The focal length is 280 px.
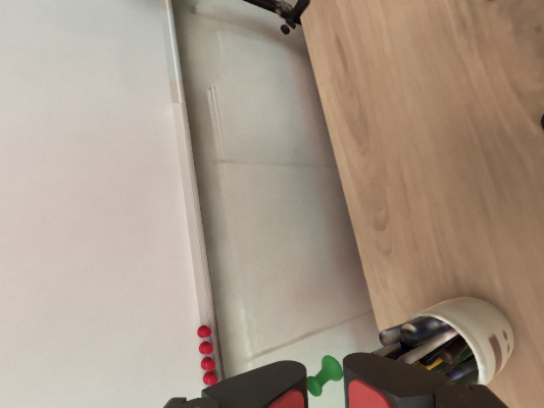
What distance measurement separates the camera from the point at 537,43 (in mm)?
251

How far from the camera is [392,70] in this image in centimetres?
38.7

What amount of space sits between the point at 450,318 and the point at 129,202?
0.397m

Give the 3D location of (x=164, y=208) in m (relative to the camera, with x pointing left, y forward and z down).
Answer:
(0.149, 0.412, 0.007)

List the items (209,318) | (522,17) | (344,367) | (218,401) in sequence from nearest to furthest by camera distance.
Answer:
(218,401) < (344,367) < (522,17) < (209,318)

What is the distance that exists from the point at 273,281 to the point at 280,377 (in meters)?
0.327

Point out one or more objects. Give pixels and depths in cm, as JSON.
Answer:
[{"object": "green pin magnet", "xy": [328, 366], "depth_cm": 16.8}, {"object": "white mug", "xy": [497, 344], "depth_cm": 24.9}]

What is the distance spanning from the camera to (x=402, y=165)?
381 millimetres

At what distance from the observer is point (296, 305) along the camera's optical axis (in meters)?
0.488

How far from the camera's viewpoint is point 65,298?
1.096ft

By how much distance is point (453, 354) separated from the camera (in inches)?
10.10

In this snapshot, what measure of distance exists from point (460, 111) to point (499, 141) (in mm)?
56

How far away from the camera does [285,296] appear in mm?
483

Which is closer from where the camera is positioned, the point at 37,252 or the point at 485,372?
the point at 485,372

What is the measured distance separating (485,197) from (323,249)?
30.4 centimetres

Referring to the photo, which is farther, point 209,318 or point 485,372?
point 209,318

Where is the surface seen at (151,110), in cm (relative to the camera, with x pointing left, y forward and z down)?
(18.0, 44.6, -14.1)

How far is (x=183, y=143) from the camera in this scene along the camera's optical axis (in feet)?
1.489
